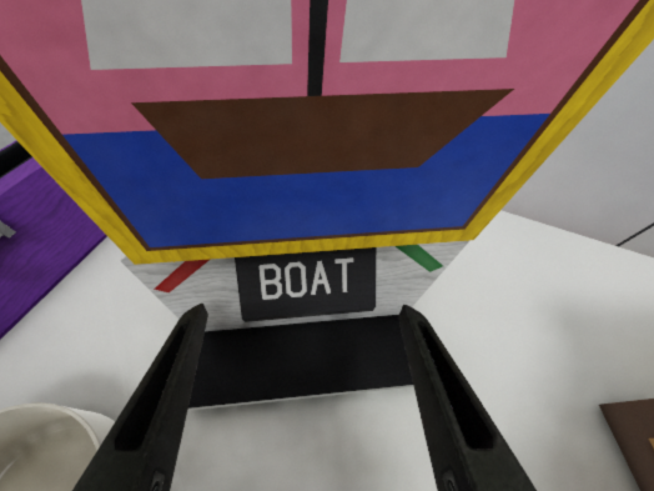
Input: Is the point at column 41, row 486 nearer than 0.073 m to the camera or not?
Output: No.
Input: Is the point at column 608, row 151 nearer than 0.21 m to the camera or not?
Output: No.
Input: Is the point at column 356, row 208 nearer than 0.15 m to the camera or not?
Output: Yes.
